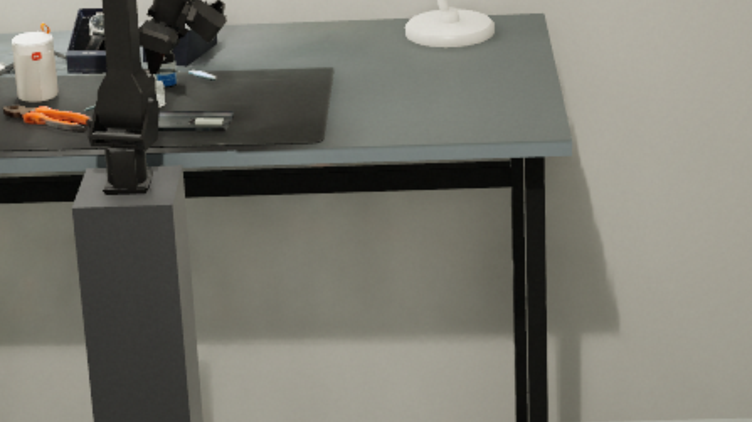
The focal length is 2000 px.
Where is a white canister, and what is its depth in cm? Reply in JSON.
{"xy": [39, 69], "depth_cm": 314.2}
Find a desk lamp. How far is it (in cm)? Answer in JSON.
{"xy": [456, 24], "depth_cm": 335.1}
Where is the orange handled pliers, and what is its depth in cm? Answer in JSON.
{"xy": [34, 115], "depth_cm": 306.3}
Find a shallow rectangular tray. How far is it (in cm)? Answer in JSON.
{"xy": [179, 118], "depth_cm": 305.5}
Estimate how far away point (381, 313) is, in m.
3.668
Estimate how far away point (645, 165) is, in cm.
354.8
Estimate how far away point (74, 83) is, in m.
3.234
